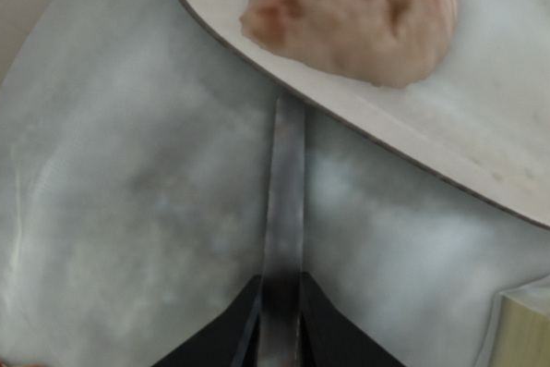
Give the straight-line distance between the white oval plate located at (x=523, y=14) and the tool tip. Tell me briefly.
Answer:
Close to 20.4 centimetres.
